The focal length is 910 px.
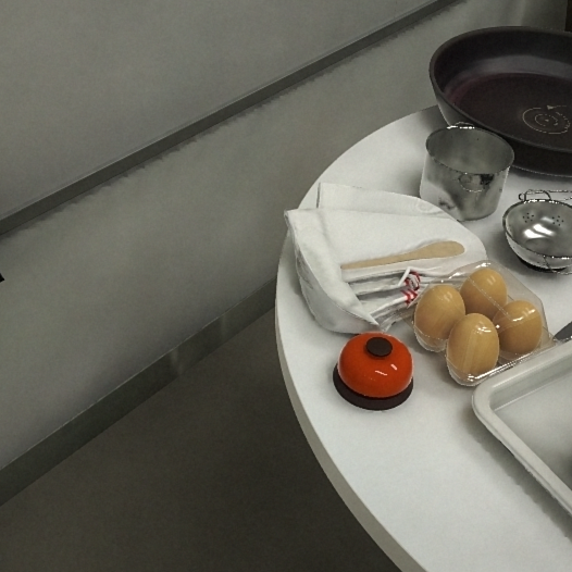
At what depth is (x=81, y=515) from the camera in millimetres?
1528

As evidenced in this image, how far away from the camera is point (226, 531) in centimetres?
152.3

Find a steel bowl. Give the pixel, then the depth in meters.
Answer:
(551, 245), 0.962 meters

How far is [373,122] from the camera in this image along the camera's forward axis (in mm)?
1900

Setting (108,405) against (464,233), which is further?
(108,405)

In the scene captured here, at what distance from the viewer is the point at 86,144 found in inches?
50.26

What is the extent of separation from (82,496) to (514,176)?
92.5cm

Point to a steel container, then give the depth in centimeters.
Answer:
(469, 181), 96.0 centimeters

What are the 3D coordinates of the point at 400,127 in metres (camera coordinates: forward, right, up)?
(1.136, 0.143, 0.197)

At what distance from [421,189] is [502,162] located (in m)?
0.095

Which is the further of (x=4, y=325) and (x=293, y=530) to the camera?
(x=293, y=530)

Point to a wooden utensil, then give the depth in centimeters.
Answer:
[429, 251], 90.9 centimeters

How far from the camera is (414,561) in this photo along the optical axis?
67.8cm

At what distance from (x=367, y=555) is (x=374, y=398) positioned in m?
0.805

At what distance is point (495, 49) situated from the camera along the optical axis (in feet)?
4.092

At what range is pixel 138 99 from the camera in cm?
131.5

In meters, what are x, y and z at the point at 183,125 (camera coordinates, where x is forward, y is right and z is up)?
(1.412, -0.159, 0.248)

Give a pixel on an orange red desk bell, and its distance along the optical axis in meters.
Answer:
(389, 365), 0.774 meters

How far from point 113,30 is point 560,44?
1.992ft

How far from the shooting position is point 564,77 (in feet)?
4.099

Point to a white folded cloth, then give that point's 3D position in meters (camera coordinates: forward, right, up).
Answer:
(353, 293), at (0.851, 0.064, -0.007)

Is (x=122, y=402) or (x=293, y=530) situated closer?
(x=293, y=530)
